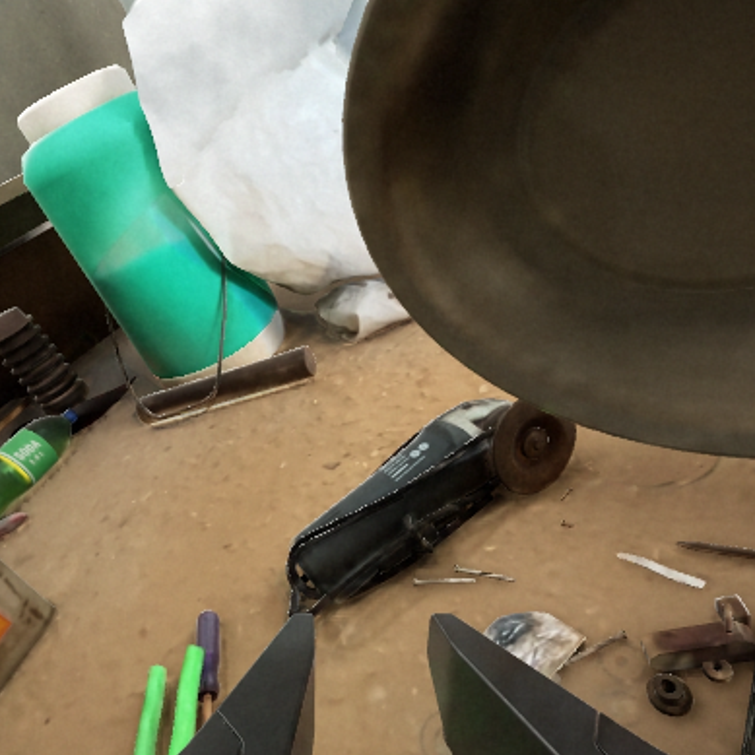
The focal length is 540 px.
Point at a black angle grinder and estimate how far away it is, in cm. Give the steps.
Pixel: (431, 457)
Edge pixels: (394, 454), (443, 539)
Size in the image = sqrt((443 - 394)**2 + (539 - 454)**2) = 98 px
True size ~ 9.5 cm
Distance from the camera = focal length * true size / size in the image = 540 * 9.5 / 98 = 52.3 cm
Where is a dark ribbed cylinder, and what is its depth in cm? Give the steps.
Pixel: (24, 354)
Edge pixels: (16, 376), (54, 345)
Size in the image = sqrt((54 - 16)**2 + (376 - 345)**2) = 49 px
True size ~ 10.5 cm
Distance from the camera = focal length * true size / size in the image = 540 * 10.5 / 49 = 115.7 cm
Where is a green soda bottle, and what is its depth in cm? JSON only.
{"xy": [12, 470], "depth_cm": 95.9}
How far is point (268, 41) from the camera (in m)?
0.814
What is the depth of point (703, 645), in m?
0.345
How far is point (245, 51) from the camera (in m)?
0.789
